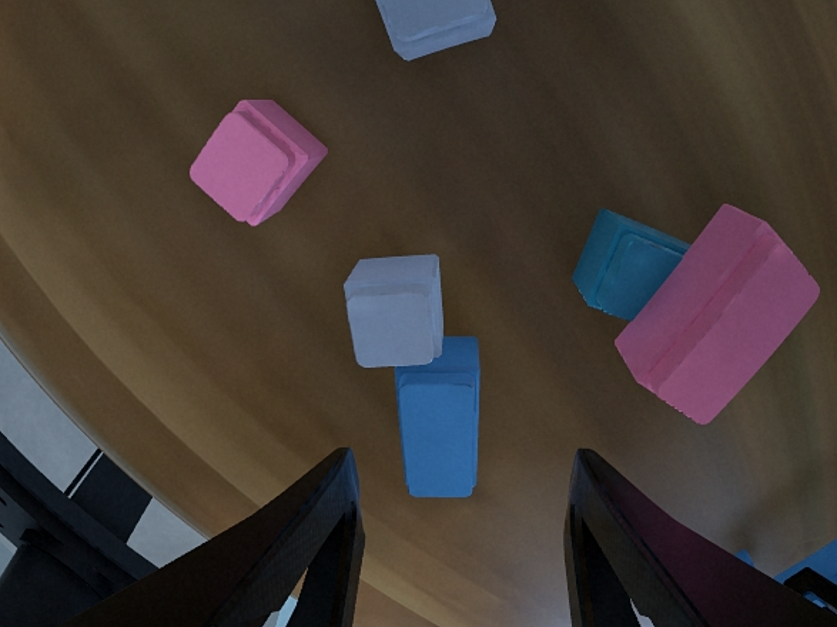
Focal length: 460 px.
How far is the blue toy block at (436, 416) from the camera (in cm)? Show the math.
Actual size: about 2.0 cm
Edge pixels: (399, 416), (479, 416)
Apparent size = 479 - 399 = 80 px
Depth = focal length * actual size / apparent size = 460 * 2.0 / 80 = 11.5 cm
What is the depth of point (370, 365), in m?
0.100
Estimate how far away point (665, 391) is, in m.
0.081
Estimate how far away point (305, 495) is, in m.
0.074
